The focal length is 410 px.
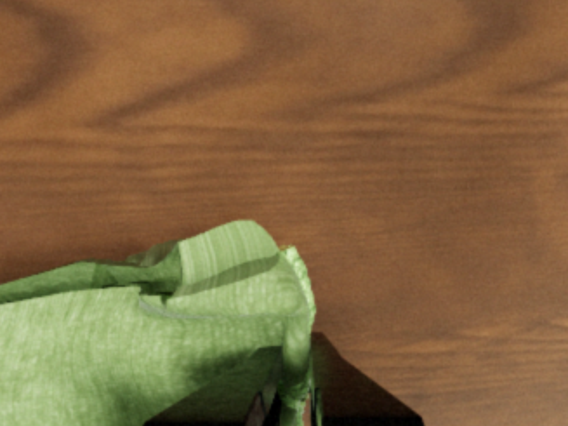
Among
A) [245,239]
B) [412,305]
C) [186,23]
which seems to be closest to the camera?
[245,239]

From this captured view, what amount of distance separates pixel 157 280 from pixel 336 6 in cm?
14.3

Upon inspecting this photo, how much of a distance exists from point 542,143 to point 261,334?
0.194 metres

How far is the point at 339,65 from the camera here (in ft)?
0.633

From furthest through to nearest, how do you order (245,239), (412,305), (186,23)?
(412,305)
(186,23)
(245,239)

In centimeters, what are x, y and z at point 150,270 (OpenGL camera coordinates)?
(-5.3, -2.2, -17.2)

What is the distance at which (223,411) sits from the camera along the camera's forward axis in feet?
0.306

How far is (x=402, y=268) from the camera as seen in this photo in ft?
0.875

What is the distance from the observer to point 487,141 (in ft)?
0.717

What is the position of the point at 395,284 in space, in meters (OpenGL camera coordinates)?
(0.075, -0.047, -0.274)

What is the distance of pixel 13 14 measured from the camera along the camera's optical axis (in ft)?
0.582

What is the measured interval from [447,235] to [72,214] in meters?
0.221

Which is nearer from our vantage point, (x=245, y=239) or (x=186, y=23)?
(x=245, y=239)

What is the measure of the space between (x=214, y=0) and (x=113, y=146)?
90mm

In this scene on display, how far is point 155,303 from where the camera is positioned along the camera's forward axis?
12.9 cm

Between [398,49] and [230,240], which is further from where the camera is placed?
[398,49]

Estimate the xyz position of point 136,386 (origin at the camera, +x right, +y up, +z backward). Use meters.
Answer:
(-0.046, -0.054, -0.139)

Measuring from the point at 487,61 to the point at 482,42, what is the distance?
11 millimetres

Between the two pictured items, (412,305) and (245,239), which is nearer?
(245,239)

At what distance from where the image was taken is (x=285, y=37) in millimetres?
185

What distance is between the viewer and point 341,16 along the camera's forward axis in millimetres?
180

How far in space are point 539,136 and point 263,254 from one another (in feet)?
0.588

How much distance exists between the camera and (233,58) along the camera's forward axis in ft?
0.623
